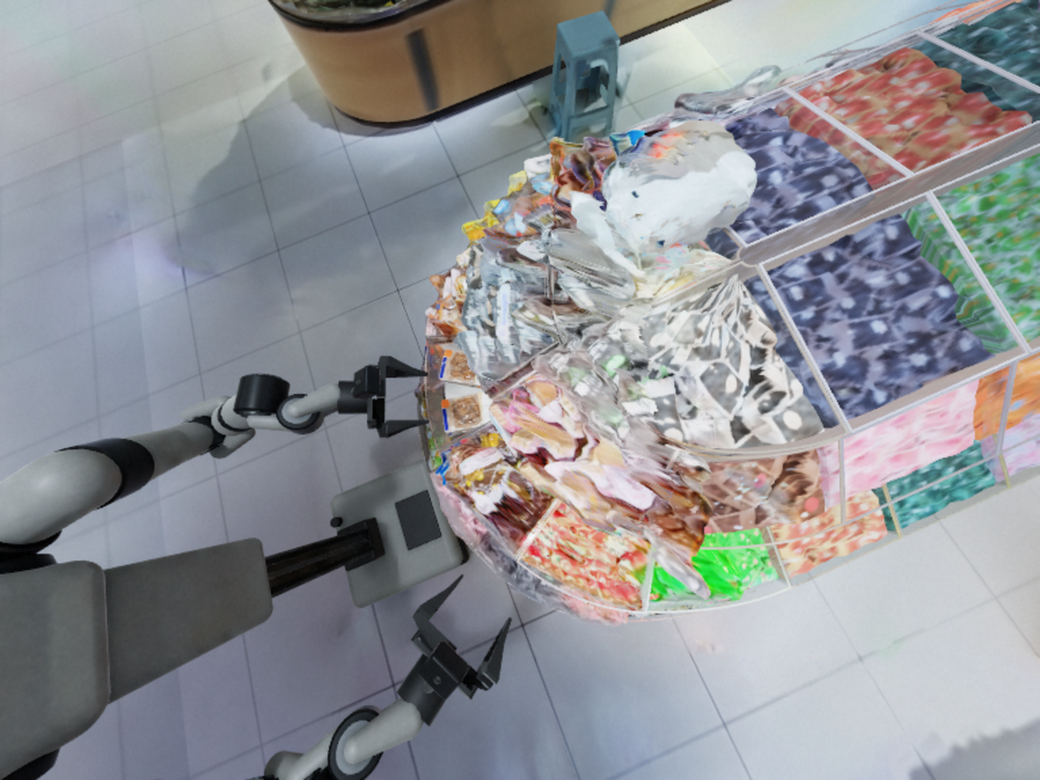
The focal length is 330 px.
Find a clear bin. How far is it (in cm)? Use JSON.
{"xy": [754, 534], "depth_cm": 43.3}
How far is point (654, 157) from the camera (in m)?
0.367
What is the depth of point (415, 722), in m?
0.376
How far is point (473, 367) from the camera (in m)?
0.455
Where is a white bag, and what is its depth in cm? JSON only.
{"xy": [660, 184], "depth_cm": 35.5}
